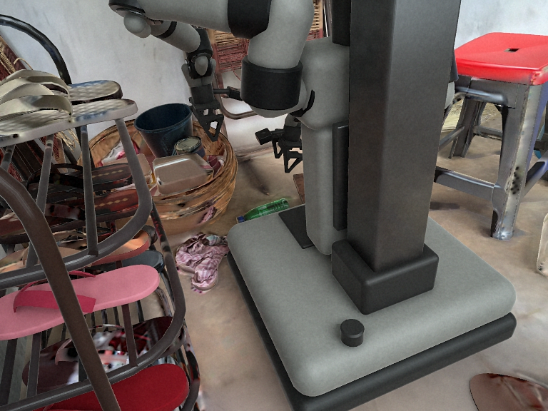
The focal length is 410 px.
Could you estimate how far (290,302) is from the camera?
787 mm

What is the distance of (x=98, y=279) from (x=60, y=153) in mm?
754

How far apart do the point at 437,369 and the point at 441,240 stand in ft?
0.876

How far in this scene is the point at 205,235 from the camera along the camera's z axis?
128.9cm

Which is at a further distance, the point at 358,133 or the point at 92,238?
the point at 358,133

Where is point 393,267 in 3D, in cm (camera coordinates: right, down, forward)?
(21.0, 10.8, 72.0)

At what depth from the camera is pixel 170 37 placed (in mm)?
820

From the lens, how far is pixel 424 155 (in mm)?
614

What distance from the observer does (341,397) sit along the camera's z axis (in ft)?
2.361

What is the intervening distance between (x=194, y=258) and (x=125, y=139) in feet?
1.962

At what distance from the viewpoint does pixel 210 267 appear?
1164 millimetres

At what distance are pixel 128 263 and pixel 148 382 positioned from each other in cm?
31.6

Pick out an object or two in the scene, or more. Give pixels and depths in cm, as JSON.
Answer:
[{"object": "pink sandal", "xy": [125, 288], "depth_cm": 60.4}, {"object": "shiny beige sandal", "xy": [51, 115], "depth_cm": 67.5}, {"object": "brownish plastic tub", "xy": [185, 178], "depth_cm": 120.5}, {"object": "pink patterned cloth", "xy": [205, 255], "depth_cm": 120.7}, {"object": "metal shoe rack", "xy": [36, 225], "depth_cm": 35.8}]

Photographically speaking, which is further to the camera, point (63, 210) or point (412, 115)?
point (63, 210)

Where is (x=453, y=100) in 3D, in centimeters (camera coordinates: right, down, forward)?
(48.7, -28.4, 111.5)

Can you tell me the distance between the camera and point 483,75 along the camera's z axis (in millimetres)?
1037

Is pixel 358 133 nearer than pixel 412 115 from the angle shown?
No

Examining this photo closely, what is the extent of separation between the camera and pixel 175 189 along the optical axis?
1.202m
